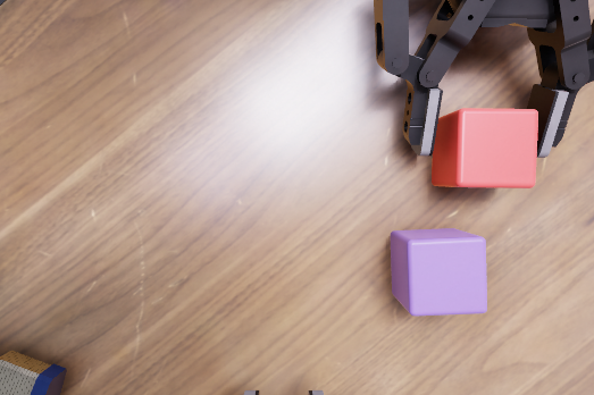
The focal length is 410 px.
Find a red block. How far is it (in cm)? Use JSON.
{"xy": [488, 133], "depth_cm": 21.3}
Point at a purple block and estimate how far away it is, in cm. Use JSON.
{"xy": [428, 271], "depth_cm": 21.7}
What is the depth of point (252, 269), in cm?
26.0
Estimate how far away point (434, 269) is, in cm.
21.7
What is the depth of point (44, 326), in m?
0.26
